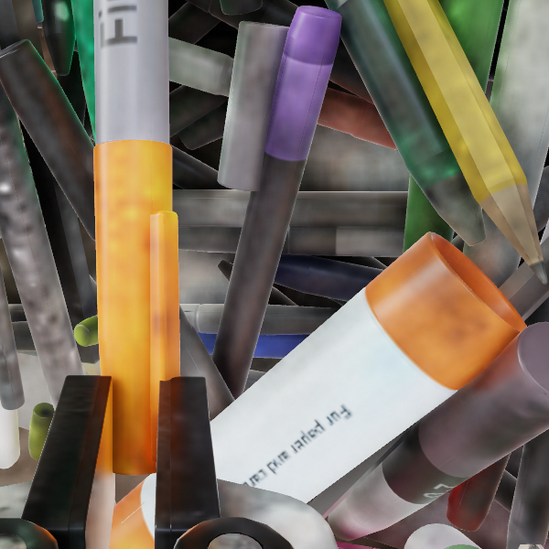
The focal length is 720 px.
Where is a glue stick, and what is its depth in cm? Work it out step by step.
Location: (306, 426)
Edges: (313, 332), (400, 432)
Size in pixels = sqrt((400 - 313)^2 + (432 - 332)^2) = 133 px
True size ≈ 2.3 cm
Distance from the camera = focal length * true size / size in pixels = 720 * 2.3 / 133 = 12.5 cm
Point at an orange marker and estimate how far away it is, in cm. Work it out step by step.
Location: (132, 38)
Edges: (95, 220), (177, 217)
Size in pixels = sqrt((177 - 95)^2 + (220 - 217)^2) = 82 px
True size ≈ 1.3 cm
Distance from the camera = focal length * true size / size in pixels = 720 * 1.3 / 82 = 11.4 cm
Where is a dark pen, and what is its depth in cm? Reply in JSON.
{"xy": [57, 139], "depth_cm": 12.3}
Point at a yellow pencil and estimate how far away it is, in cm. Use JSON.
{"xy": [443, 53], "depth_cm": 11.4}
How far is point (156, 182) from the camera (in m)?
0.110
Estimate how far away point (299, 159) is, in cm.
13.2
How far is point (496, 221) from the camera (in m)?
0.110
